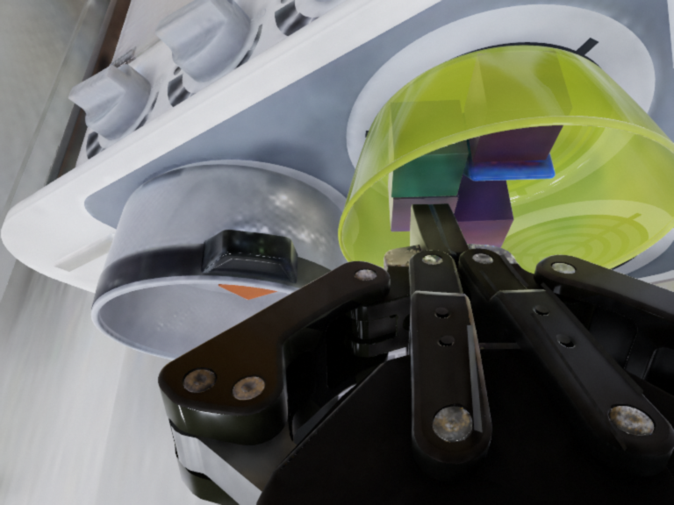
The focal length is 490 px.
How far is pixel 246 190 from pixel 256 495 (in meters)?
0.147

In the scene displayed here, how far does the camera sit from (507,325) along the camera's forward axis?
0.320ft

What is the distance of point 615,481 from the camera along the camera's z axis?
6.9 centimetres

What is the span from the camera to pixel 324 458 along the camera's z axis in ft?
0.240

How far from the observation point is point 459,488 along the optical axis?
0.068 metres

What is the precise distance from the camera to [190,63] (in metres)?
0.217

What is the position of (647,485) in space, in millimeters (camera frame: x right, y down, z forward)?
(43, 32, 69)

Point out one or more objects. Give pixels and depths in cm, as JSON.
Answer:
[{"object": "hob knob", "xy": [125, 96], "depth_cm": 24.8}, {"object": "thin grey strip", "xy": [87, 252], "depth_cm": 28.5}, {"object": "blue block", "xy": [548, 169], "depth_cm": 16.8}]

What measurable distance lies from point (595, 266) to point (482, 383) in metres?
0.058

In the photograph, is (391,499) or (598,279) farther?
(598,279)

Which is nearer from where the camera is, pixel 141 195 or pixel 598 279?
pixel 598 279

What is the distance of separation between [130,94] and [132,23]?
0.107 m

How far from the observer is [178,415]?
85mm

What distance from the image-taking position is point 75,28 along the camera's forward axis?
0.765 m

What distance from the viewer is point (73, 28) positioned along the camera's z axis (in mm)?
763

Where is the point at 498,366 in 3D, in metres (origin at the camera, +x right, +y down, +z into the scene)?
(0.031, 0.021, 0.093)

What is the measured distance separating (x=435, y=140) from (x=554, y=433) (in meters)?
0.085

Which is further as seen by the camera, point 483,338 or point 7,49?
point 7,49
